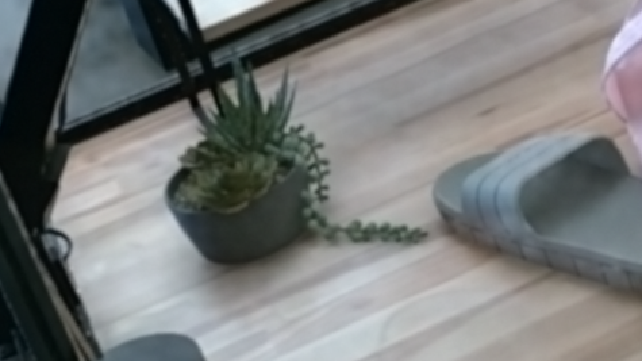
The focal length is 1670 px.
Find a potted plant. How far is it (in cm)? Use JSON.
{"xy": [223, 181], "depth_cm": 124.9}
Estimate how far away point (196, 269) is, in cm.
129.9
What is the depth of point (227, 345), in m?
1.189
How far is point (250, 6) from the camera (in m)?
1.345
